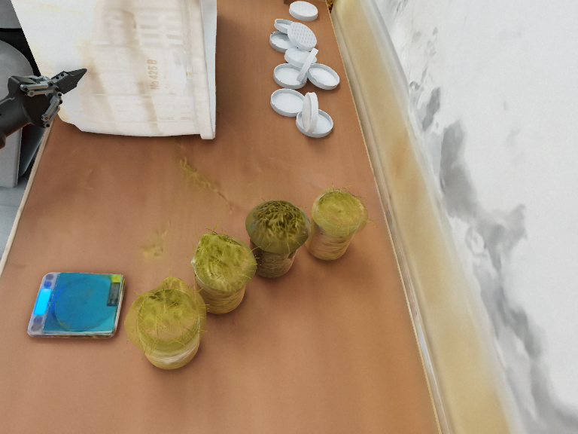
The lid @ column 280, row 97 lies at roughly 1066 mm from the camera.
Taking depth into account, pixel column 425, row 94 and pixel column 411, row 290 are 388 mm apart.
From the camera's viewpoint, the closer of pixel column 373, row 251 and the blue digital scale @ column 65, row 297 is the blue digital scale @ column 65, row 297.
Comparing pixel column 557, row 4 with pixel column 411, row 290, the nearer to the camera is pixel column 557, row 4.
Of the pair pixel column 549, row 91 and pixel column 132, row 89, the one farther out is pixel column 132, row 89.
The depth of pixel column 425, row 94 is 840 mm.
